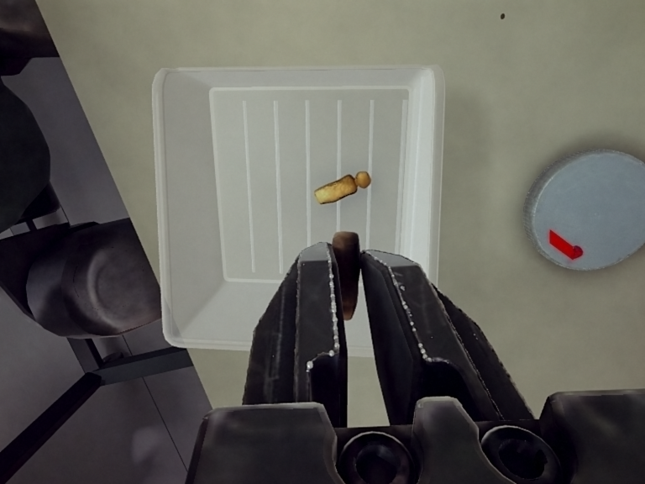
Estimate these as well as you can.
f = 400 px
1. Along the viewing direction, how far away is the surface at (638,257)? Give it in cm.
The surface at (638,257) sits about 17.7 cm away.
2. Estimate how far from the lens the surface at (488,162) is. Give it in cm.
17.1 cm.
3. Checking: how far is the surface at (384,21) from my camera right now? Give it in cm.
Roughly 15.9 cm.
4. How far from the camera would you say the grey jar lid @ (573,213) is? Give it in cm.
16.5 cm from the camera.
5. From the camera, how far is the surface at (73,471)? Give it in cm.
It's roughly 131.5 cm from the lens.
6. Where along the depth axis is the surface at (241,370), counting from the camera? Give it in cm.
Somewhere near 21.3 cm.
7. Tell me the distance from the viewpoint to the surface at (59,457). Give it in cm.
About 130.2 cm.
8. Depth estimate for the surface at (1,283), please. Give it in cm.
The depth is 30.6 cm.
